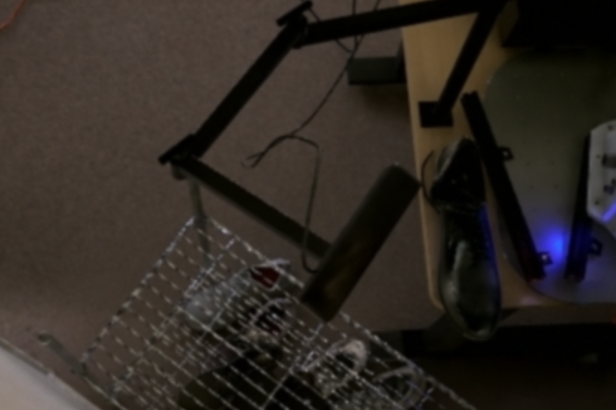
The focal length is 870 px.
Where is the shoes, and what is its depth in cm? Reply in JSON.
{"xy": [461, 255], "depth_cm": 132.2}
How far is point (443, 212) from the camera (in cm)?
133.6
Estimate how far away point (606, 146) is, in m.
1.392
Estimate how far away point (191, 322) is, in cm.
226.2
